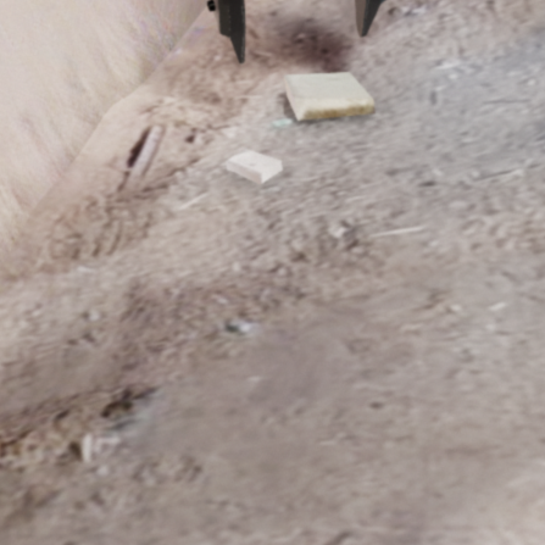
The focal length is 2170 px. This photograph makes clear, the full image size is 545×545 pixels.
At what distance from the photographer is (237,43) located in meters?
1.03

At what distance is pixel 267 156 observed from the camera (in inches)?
40.66

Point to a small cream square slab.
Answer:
(318, 87)

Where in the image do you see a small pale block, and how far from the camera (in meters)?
[245,159], 1.034 meters

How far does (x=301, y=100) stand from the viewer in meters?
1.07

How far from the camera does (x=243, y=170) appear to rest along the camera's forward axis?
1.03m

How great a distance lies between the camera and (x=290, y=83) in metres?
1.08

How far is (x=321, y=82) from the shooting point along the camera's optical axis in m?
1.09

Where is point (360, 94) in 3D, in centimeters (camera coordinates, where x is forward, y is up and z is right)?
(107.5, 8.8, 4.4)

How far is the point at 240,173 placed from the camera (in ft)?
3.38

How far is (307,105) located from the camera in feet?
3.51
